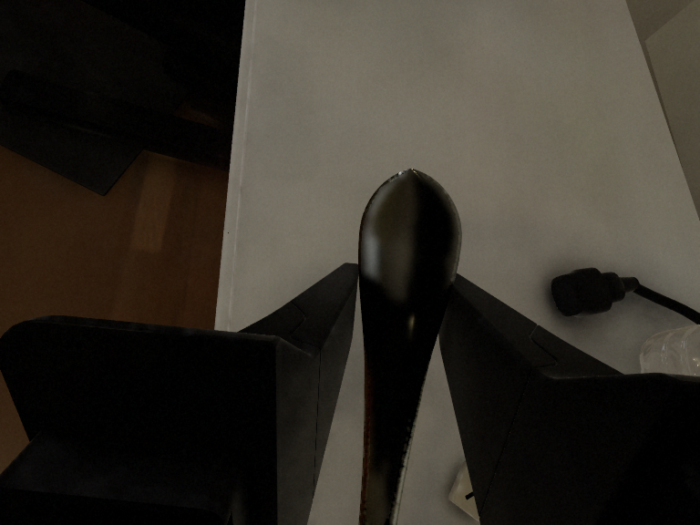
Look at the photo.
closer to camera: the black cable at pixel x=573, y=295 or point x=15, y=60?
black cable at pixel x=573, y=295
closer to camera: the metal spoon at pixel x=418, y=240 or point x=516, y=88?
metal spoon at pixel x=418, y=240
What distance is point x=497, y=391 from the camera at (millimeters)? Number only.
72
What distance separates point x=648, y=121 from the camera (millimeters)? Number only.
344
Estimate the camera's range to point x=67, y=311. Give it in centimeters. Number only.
69.3
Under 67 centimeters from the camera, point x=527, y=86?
yes
